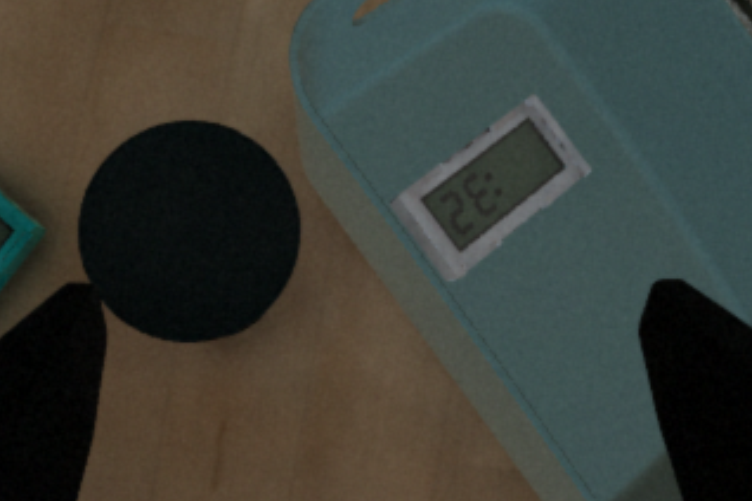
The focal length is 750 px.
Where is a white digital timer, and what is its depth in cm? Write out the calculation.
Pixel: (514, 166)
Edge pixels: (461, 148), (519, 226)
Size in the image = √((519 - 461)² + (226 - 148)²) = 97 px
True size ≈ 3.2 cm
Depth = focal length · true size / size in the image = 750 · 3.2 / 97 = 24.7 cm
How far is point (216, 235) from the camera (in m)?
0.15
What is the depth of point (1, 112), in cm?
25.2
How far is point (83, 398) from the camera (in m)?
0.09
